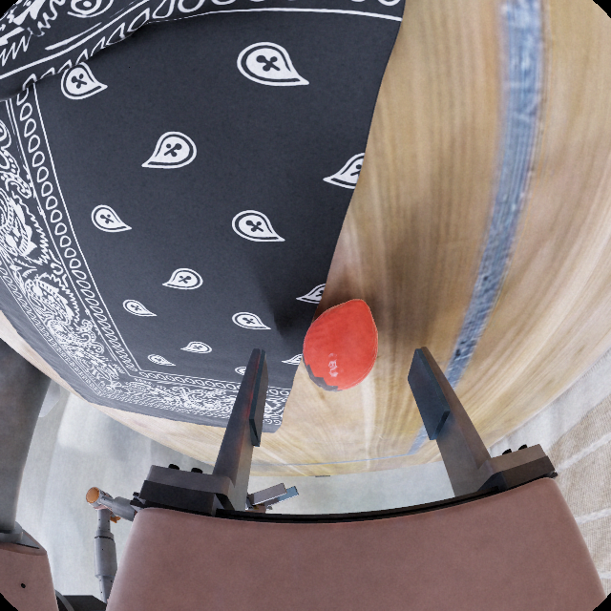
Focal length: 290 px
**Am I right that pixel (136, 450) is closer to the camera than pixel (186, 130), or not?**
no

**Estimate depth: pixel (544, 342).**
19.8 centimetres

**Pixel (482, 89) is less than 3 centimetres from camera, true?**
no

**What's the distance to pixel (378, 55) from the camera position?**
6.4 centimetres

